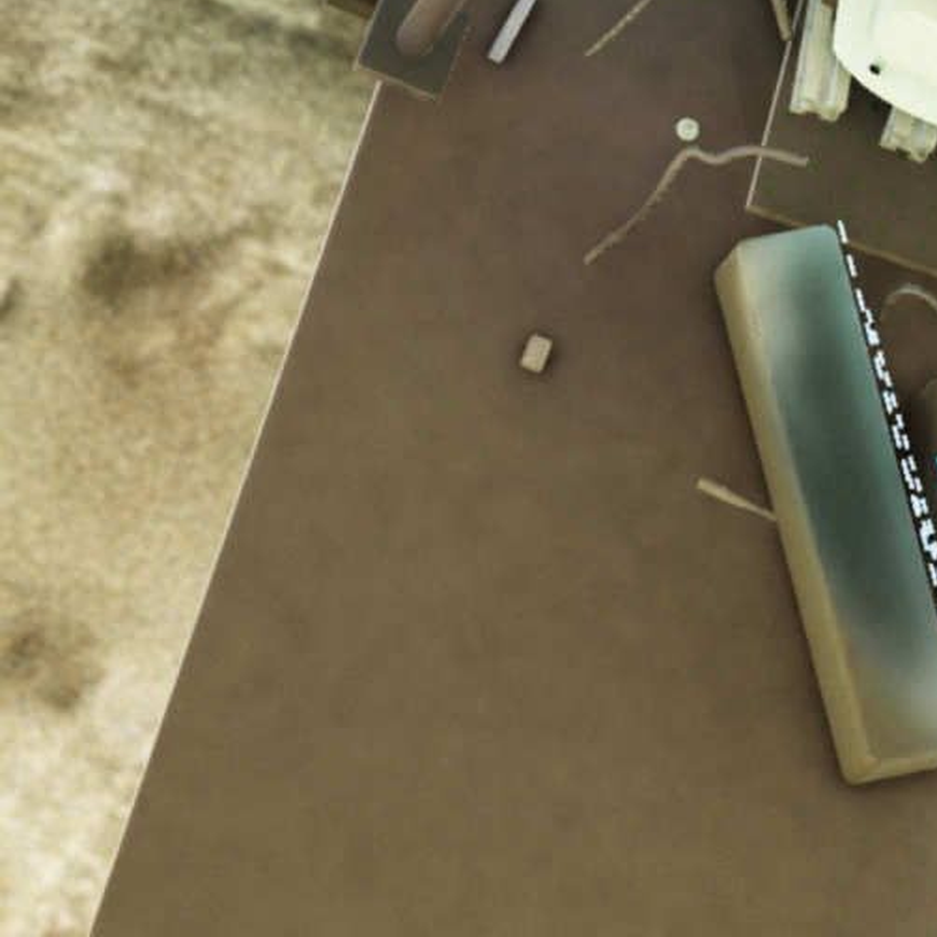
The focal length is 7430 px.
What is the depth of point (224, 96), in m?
5.28
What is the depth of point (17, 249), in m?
5.20
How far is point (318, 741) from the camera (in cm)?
439.0
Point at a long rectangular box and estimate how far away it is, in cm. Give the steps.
Position in the image: (794, 342)
Opposite edges: (770, 235), (910, 772)
Size in the image = sqrt((910 - 770)^2 + (772 - 235)^2) = 555 px
Actual size: about 33.8 cm
Distance = focal length * actual size / size in the image = 7430 * 33.8 / 555 = 452.5 cm
